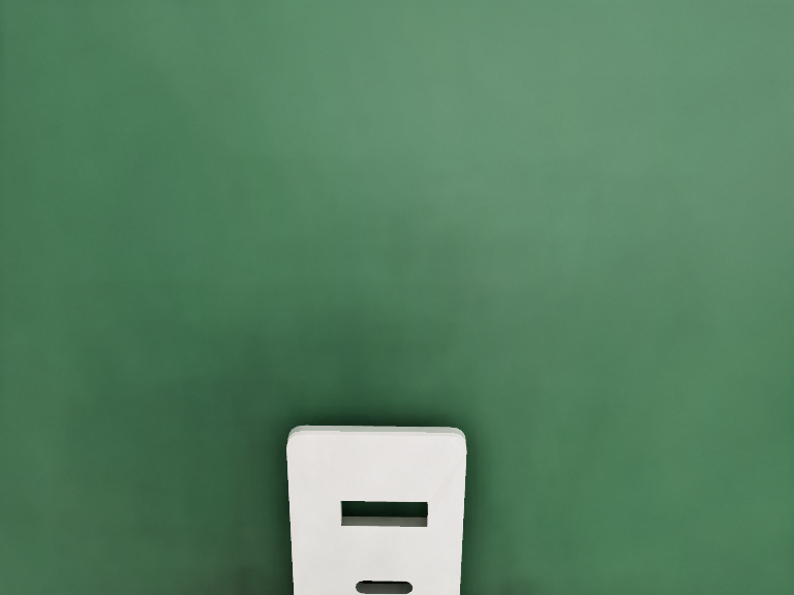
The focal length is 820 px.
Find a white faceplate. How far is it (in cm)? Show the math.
Pixel: (382, 469)
Endpoints: (289, 510), (462, 510)
Size in the image = 462 - 289 = 173 px
True size ~ 2.3 cm
Distance = focal length * true size / size in the image = 820 * 2.3 / 173 = 10.9 cm
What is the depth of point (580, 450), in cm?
10.9
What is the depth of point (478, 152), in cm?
9.4
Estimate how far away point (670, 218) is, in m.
0.10
